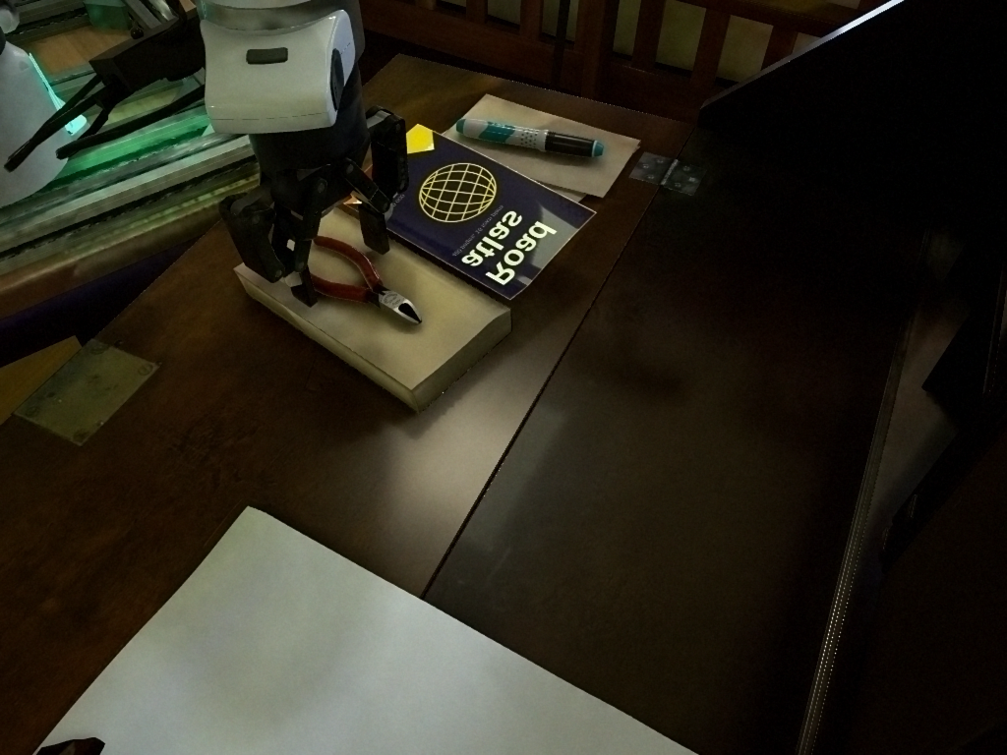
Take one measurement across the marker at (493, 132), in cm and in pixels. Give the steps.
True size ≈ 8.6 cm
Endpoints: (456, 127), (545, 140)
Apparent size = √((545 - 456)² + (140 - 127)²) = 90 px
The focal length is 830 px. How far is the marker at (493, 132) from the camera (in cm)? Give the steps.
Depth = focal length × true size / apparent size = 830 × 8.6 / 90 = 79.3 cm
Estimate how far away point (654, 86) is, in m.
1.352
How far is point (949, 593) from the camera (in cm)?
37.1
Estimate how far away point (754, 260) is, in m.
0.681
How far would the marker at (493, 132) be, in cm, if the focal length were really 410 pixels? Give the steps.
Depth = focal length × true size / apparent size = 410 × 8.6 / 90 = 39.2 cm
